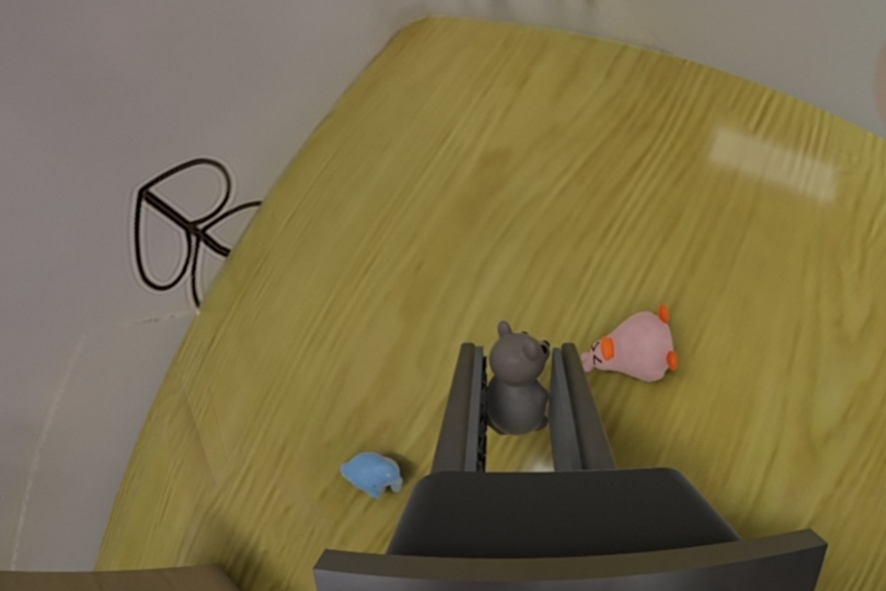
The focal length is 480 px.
Along the approach vector, what's the offset from the TCP to the small pink duck figurine @ column 638, row 351? No need to be exact.

0.03 meters

How far should you strafe to line up with the light blue figurine @ column 363, row 473? No need to be exact.

Left by 0.06 meters

How much do the fingers need to go left or right to get in line with the small pink duck figurine @ column 638, row 351? No need to be exact.

Right by 0.05 meters

Robot self-check: advance 0.04 meters in gripper direction; still short of the light blue figurine @ column 363, row 473? True or false?

False

According to the camera on the gripper, do we move up or down to point at the light blue figurine @ column 363, row 473?

Down

